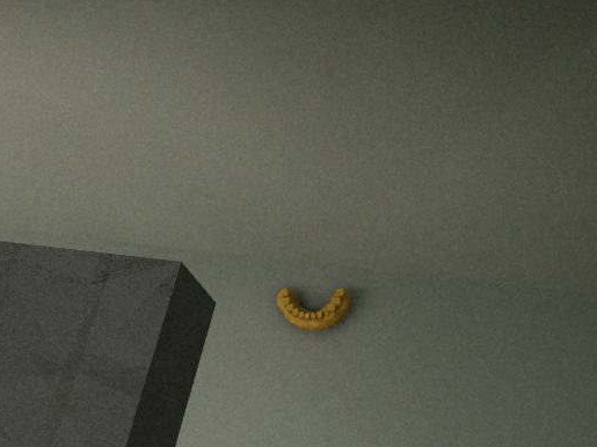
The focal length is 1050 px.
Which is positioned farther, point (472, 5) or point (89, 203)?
point (89, 203)

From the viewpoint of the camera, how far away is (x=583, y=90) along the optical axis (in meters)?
0.57

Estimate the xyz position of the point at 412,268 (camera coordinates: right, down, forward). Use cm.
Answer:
(9.4, 3.7, 86.7)

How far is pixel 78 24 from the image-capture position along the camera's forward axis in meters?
0.62

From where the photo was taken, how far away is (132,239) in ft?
3.10

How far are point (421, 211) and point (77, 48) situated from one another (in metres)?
0.27

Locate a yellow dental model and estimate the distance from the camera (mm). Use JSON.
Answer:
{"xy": [292, 315], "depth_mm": 874}

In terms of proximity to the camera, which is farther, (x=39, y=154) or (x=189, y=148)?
(x=39, y=154)

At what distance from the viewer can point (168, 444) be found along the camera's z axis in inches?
14.45

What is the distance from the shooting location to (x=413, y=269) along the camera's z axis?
34.21 inches

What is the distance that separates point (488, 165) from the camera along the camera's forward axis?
26.57 inches

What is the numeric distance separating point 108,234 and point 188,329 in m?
0.59

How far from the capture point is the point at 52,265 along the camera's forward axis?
37.0cm

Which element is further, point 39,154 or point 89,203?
point 89,203

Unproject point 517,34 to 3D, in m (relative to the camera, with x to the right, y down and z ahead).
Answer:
(0.112, -0.097, 0.540)

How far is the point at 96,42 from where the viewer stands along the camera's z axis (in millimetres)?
637

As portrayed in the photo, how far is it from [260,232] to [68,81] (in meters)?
0.23

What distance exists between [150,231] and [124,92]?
24.7cm
